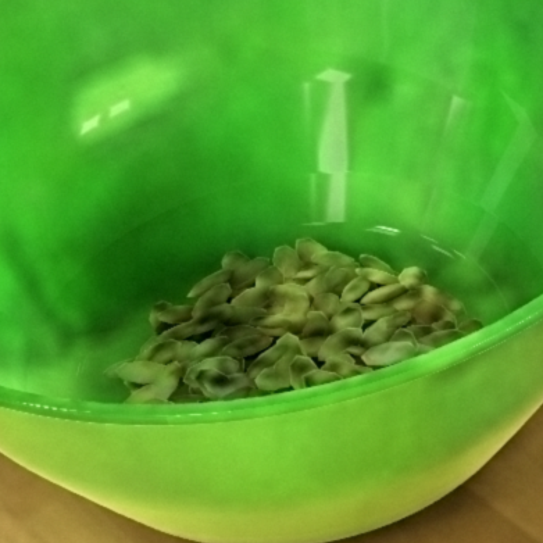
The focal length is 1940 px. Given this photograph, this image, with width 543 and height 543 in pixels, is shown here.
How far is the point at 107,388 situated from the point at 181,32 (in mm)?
79

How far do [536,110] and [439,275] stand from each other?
4.1cm

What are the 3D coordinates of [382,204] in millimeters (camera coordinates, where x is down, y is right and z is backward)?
(-14, 24, -415)

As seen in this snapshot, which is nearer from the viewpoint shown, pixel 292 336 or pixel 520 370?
pixel 520 370

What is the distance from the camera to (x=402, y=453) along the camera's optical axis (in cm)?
30.8

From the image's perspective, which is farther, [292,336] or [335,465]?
[292,336]

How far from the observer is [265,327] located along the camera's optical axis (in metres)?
0.390

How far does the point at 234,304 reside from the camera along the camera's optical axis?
1.313 feet

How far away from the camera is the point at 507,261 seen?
39.3 centimetres

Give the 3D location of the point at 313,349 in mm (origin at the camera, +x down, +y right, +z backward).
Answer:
(15, 8, -383)

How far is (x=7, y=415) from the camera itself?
30.3 centimetres

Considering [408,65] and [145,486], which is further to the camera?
[408,65]

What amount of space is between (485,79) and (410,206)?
0.105 ft

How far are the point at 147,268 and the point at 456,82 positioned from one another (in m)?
0.076

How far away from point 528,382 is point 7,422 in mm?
84

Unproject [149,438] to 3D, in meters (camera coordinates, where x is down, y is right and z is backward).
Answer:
(0.025, -0.019, -0.294)

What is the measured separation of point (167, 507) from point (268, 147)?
0.397 feet

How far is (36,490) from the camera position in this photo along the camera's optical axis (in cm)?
37.7

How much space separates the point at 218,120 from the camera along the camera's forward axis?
41.9cm

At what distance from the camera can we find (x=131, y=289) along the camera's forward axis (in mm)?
412

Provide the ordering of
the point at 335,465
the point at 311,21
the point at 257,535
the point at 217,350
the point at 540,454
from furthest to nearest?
the point at 311,21
the point at 217,350
the point at 540,454
the point at 257,535
the point at 335,465

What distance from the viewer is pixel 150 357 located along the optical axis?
391 mm

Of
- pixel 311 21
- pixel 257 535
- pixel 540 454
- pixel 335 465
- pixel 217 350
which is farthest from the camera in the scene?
pixel 311 21
